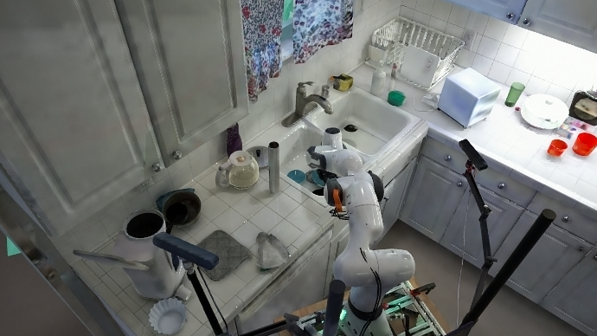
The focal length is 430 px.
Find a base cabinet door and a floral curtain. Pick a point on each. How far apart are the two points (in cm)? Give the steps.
Base cabinet door: at (430, 216), depth: about 270.2 cm
Floral curtain: at (317, 27), depth: about 204.8 cm
Gap in the image plane: about 117.9 cm
Depth gap = 270.2 - 204.8 = 65.4 cm
Straight-line distance = sqrt(gap in the image plane^2 + depth gap^2) = sqrt(117.9^2 + 65.4^2) = 134.8 cm
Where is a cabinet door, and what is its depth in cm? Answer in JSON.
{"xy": [153, 9], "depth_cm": 104.9}
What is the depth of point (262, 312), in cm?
182.2
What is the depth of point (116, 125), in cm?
114.4
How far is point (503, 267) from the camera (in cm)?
118.1
